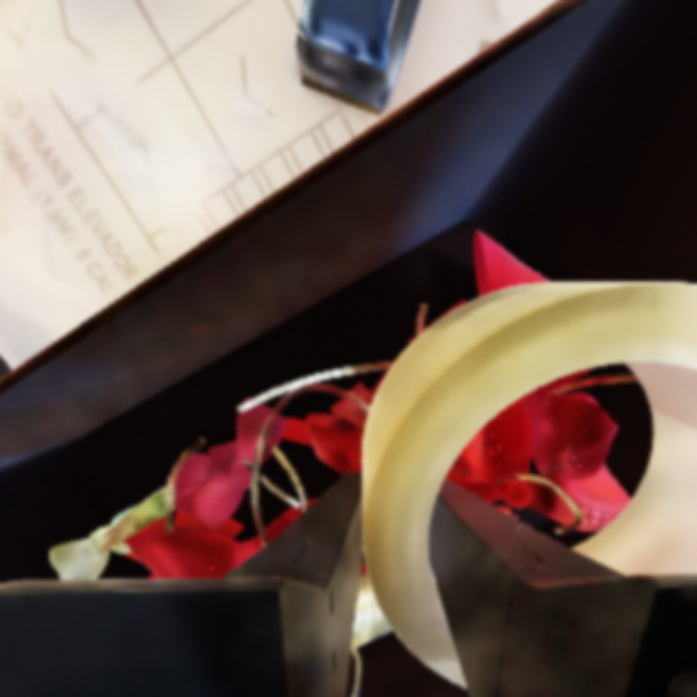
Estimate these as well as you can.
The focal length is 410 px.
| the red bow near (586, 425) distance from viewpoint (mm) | 158 |
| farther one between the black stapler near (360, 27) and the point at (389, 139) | black stapler near (360, 27) |
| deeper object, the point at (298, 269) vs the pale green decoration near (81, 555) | pale green decoration near (81, 555) |
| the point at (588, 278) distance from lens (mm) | 147 |
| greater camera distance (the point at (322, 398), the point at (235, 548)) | point at (322, 398) |
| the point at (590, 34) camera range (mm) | 89 |
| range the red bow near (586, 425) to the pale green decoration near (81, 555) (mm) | 226 |
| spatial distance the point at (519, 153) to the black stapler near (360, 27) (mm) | 64 |
